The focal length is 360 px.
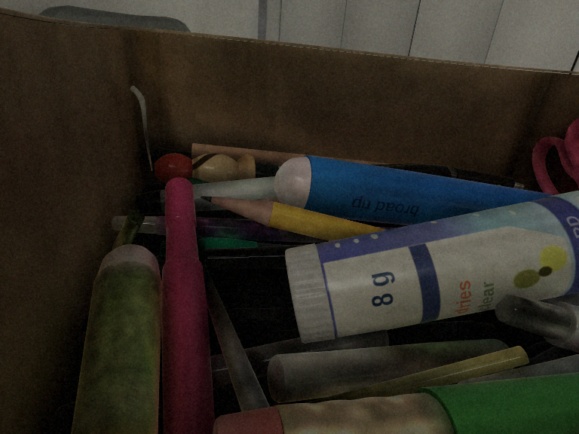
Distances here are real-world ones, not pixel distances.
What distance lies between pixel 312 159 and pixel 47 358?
0.08 m

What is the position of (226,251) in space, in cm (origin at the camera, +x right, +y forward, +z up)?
(-1.8, 10.0, -1.0)

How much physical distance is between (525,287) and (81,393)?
0.289ft

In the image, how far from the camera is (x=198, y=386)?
0.227ft

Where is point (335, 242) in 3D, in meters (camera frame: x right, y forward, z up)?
(0.011, 0.084, -0.006)

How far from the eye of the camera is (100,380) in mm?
60

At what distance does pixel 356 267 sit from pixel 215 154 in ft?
0.33

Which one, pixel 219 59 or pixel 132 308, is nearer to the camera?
pixel 132 308

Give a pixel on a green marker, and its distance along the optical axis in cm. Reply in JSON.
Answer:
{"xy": [118, 316], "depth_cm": 7.1}

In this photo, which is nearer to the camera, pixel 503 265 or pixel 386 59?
pixel 503 265

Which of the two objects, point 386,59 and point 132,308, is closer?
point 132,308

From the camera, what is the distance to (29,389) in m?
0.07

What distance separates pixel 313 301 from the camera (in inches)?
2.98

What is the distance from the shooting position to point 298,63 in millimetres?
165

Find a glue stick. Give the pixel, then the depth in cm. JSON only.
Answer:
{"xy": [372, 265], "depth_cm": 7.7}

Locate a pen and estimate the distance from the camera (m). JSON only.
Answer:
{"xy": [510, 310], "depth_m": 0.074}

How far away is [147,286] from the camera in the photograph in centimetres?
8.1

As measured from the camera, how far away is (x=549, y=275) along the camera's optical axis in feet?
0.25

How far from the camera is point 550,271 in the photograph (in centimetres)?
7.5

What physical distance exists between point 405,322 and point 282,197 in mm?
48

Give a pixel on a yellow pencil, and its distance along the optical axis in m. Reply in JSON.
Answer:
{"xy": [332, 232], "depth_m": 0.093}
